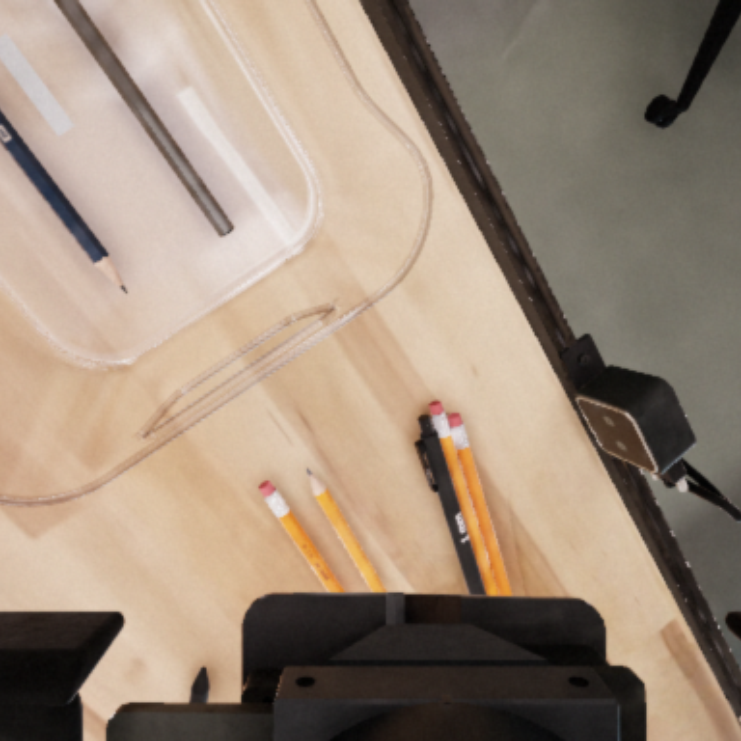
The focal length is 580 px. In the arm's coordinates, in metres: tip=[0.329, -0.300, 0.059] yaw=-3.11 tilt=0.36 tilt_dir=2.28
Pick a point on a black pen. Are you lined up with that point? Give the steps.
Black pen: pixel (462, 543)
Where the gripper would land: (328, 447)
Offset right in the image ≈ 0.074 m
Offset up in the image ≈ -0.062 m
Image right, in the arm's axes = (cos(yaw), sin(yaw)) = (cos(-3.11), sin(-3.11)) = (-1.000, -0.032)
Image up, in the arm's axes = (-sin(yaw), cos(yaw)) = (0.032, -1.000)
Move = offset right · image right + offset up · image up = 0.074 · (-1.000, -0.032) + (-0.062) · (0.032, -1.000) = (-0.076, 0.060) m
Target = tip + move = (0.329, -0.300) + (-0.076, 0.060) = (0.253, -0.240) m
Distance to move = √((-0.076)² + 0.060²) = 0.097 m
Lined up (within 0.02 m)? 0.097 ≥ 0.02, so no
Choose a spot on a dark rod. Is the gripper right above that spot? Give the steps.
Dark rod: pixel (83, 31)
Where the gripper would land: (328, 447)
Offset right in the image ≈ -0.094 m
Offset up in the image ≈ 0.188 m
Image right, in the arm's axes = (cos(yaw), sin(yaw)) = (cos(-3.11), sin(-3.11)) = (-1.000, -0.032)
Image up, in the arm's axes = (-sin(yaw), cos(yaw)) = (0.032, -1.000)
Move = offset right · image right + offset up · image up = -0.094 · (-1.000, -0.032) + 0.188 · (0.032, -1.000) = (0.100, -0.185) m
Target = tip + move = (0.329, -0.300) + (0.100, -0.185) = (0.429, -0.485) m
Distance to move = √(0.100² + (-0.185)²) = 0.210 m
Lined up (within 0.02 m)? 0.210 ≥ 0.02, so no
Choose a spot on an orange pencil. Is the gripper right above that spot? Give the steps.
Orange pencil: pixel (278, 510)
Where the gripper would land: (328, 447)
Offset right in the image ≈ -0.028 m
Offset up in the image ≈ -0.029 m
Image right, in the arm's axes = (cos(yaw), sin(yaw)) = (cos(-3.11), sin(-3.11)) = (-1.000, -0.032)
Image up, in the arm's axes = (-sin(yaw), cos(yaw)) = (0.032, -1.000)
Move = offset right · image right + offset up · image up = -0.028 · (-1.000, -0.032) + (-0.029) · (0.032, -1.000) = (0.027, 0.030) m
Target = tip + move = (0.329, -0.300) + (0.027, 0.030) = (0.356, -0.270) m
Distance to move = √(0.027² + 0.030²) = 0.040 m
Lined up (within 0.02 m)? 0.040 ≥ 0.02, so no
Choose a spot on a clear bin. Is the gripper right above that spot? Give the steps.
Clear bin: pixel (307, 182)
Where the gripper would land: (328, 447)
Offset right in the image ≈ -0.008 m
Offset up in the image ≈ 0.133 m
Image right, in the arm's axes = (cos(yaw), sin(yaw)) = (cos(-3.11), sin(-3.11)) = (-1.000, -0.032)
Image up, in the arm's axes = (-sin(yaw), cos(yaw)) = (0.032, -1.000)
Move = offset right · image right + offset up · image up = -0.008 · (-1.000, -0.032) + 0.133 · (0.032, -1.000) = (0.012, -0.133) m
Target = tip + move = (0.329, -0.300) + (0.012, -0.133) = (0.341, -0.433) m
Distance to move = √(0.012² + (-0.133)²) = 0.134 m
Lined up (within 0.02 m)? 0.134 ≥ 0.02, so no
